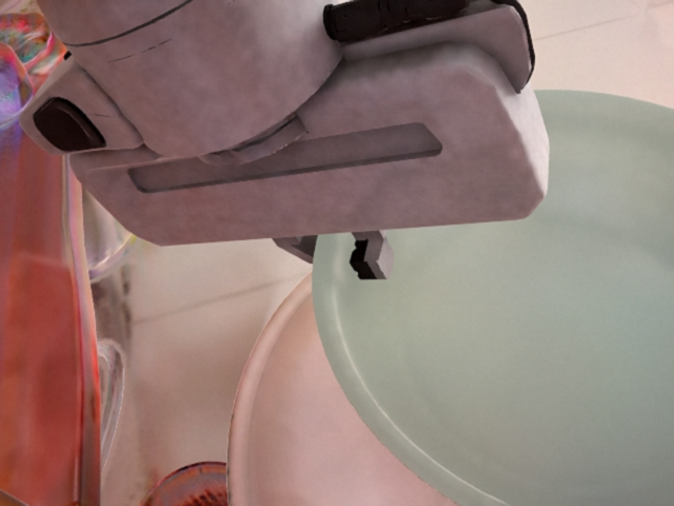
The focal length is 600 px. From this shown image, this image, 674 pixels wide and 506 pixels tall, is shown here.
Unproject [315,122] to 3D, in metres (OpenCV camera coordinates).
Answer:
(-0.008, -0.046, 0.210)

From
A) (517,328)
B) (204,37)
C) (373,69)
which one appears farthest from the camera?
(517,328)

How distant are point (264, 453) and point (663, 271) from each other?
25.2cm

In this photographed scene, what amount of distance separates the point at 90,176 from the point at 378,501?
0.222 m

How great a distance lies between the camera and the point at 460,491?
0.207m

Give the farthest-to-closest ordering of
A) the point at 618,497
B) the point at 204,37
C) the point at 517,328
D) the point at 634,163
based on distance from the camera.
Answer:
the point at 634,163 > the point at 517,328 > the point at 618,497 > the point at 204,37

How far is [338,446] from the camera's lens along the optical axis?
0.348m

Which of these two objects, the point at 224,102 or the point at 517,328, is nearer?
the point at 224,102

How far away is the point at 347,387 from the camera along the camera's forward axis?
233 mm

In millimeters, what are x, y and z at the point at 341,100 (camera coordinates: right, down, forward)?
(2, -51, 199)

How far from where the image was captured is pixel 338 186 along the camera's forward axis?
0.768 feet

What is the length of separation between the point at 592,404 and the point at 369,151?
0.545 feet

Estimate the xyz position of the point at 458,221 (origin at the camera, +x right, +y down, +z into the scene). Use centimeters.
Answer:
(4.7, -1.2, 23.3)

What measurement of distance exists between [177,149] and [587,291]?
0.227 metres

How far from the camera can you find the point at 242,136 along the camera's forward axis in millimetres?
193

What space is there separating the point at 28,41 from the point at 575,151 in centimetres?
41.1

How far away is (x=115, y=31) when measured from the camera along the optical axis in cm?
16.7

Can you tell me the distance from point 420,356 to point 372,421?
86 millimetres

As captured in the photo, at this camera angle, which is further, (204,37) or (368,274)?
(368,274)

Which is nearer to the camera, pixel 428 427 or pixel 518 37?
pixel 518 37

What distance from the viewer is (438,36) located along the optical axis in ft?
0.613

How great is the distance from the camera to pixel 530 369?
29.5 centimetres

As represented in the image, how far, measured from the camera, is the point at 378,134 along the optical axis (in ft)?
0.691
